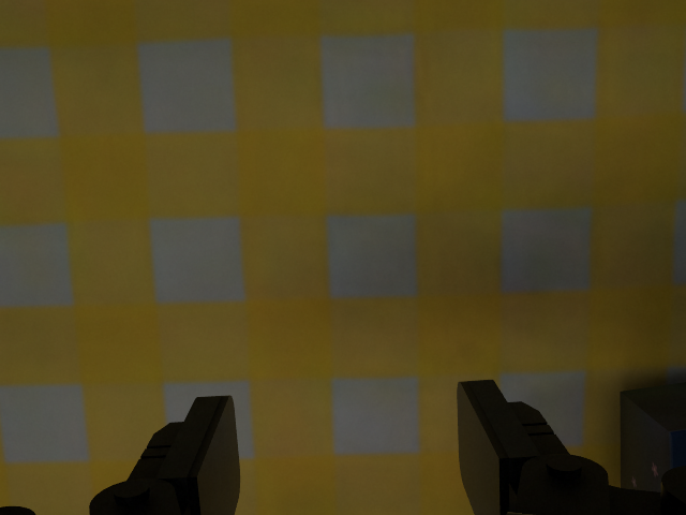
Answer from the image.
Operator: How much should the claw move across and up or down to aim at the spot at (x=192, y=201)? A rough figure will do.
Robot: 5 cm left, 4 cm up
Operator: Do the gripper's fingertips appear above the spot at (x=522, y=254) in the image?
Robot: no
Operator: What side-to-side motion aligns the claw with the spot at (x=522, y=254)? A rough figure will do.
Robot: 6 cm right
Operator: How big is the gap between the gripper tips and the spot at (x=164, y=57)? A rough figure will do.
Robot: 14 cm
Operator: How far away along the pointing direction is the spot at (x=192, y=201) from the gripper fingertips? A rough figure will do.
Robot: 10 cm
